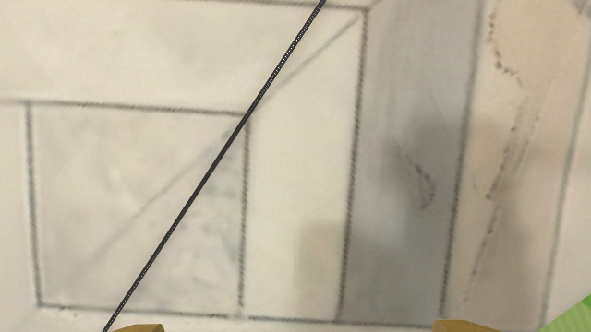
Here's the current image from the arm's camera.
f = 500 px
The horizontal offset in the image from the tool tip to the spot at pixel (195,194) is five centimetres to the left.
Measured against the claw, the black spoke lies left.
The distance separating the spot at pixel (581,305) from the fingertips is twenty-four centimetres.
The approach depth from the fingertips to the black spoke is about sixteen centimetres.
